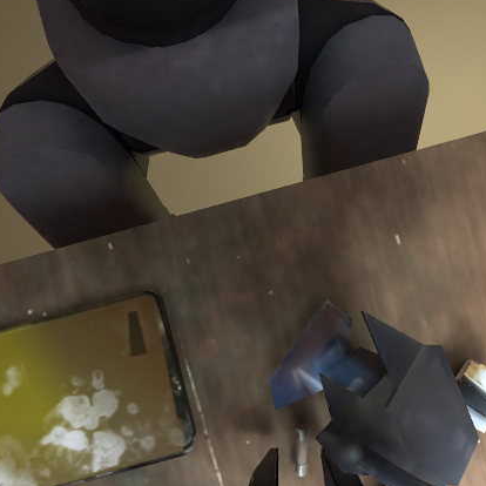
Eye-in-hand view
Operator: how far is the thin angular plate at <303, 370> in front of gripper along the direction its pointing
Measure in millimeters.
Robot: 10
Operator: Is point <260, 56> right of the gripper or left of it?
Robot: left
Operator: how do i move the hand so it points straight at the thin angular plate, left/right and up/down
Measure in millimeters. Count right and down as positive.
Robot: (+2, -32)
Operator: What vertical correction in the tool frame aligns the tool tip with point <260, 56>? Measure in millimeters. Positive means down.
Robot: -175
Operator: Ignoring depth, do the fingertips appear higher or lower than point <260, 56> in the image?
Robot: lower
